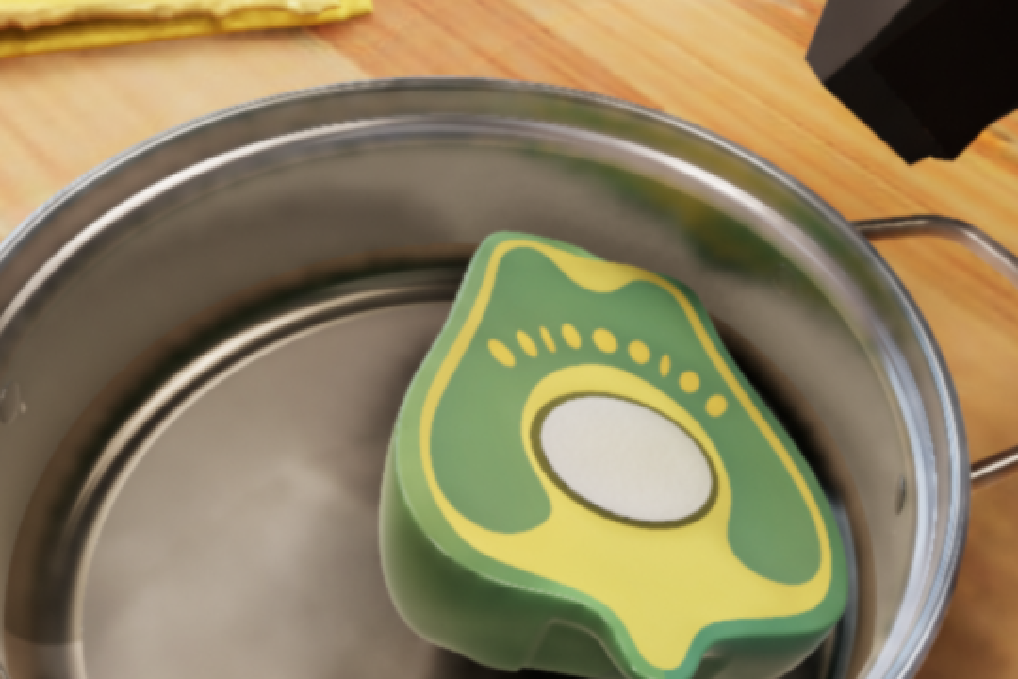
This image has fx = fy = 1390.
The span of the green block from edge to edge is 5 cm.
